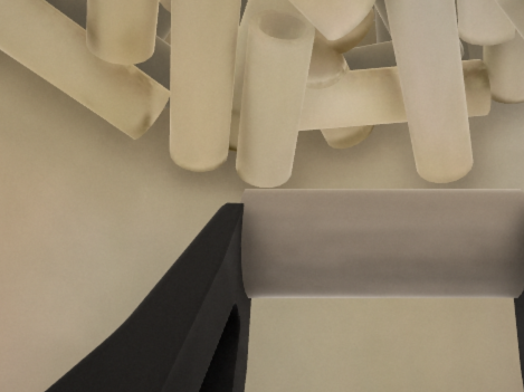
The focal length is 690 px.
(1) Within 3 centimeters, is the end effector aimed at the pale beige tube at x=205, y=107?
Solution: No
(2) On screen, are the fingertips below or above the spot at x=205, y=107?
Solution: Below
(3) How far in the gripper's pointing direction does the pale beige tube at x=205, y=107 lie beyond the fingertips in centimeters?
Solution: 7.7 centimeters
